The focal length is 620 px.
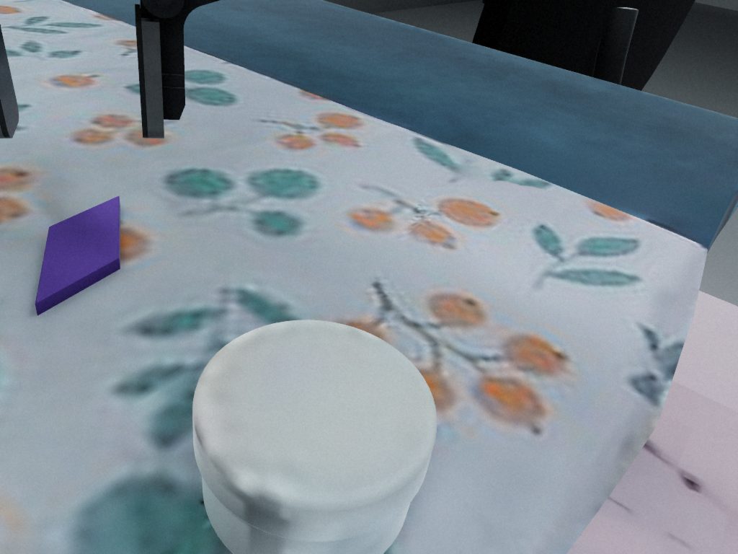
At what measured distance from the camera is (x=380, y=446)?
0.417 ft

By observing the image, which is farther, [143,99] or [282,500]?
[143,99]

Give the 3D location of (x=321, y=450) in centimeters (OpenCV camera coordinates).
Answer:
(-1.0, 3.5, 12.4)

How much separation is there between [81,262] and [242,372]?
0.103 m

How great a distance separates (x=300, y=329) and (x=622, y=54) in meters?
0.740

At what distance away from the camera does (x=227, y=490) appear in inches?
4.75

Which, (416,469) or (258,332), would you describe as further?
(258,332)

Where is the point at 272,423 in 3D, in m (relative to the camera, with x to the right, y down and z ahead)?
(-0.020, 0.030, 0.129)

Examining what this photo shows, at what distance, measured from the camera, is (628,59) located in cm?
85.9

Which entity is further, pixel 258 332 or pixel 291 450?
pixel 258 332

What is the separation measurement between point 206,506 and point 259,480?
3.1 cm

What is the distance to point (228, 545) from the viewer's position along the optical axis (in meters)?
0.134

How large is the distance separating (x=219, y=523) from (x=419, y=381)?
0.054 meters

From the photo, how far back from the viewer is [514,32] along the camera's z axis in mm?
634

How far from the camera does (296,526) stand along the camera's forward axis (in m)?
0.118

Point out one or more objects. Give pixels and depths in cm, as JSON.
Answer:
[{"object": "pale round jar", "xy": [316, 422], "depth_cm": 13.1}]

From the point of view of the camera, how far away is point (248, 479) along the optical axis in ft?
0.383

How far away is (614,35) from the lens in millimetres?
747
